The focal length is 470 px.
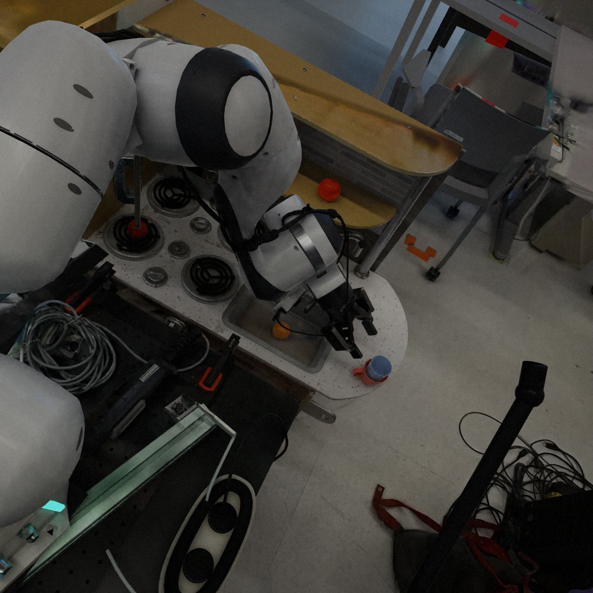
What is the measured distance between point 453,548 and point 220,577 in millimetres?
784

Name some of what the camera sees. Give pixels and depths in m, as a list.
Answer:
- grey chair [457, 116]: 1.476 m
- headset [197, 559]: 0.606 m
- grey cable [88, 334]: 0.751 m
- red ball [326, 191]: 0.952 m
- blue cup [377, 369]: 1.056 m

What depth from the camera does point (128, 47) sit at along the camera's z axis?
416 millimetres

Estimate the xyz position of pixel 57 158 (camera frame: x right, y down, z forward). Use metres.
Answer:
(-0.165, -0.095, 0.323)

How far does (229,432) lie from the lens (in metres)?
0.64

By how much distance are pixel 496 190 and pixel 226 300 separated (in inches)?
43.24

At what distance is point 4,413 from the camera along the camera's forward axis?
29.5cm

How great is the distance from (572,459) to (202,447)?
63.91 inches

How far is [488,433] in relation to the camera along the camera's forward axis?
1.74m

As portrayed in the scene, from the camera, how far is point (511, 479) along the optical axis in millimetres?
1644

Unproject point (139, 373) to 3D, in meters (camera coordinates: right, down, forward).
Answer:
(-0.246, 0.120, 0.731)

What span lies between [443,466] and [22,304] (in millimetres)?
1399

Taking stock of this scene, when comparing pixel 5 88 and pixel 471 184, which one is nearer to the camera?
pixel 5 88

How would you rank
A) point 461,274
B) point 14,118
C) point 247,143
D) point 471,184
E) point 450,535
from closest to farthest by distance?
point 14,118, point 247,143, point 450,535, point 471,184, point 461,274

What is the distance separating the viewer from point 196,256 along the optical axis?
110.0 centimetres

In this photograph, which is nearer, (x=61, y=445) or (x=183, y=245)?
(x=61, y=445)

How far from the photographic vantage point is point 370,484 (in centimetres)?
151.4

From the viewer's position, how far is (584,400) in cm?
194.7
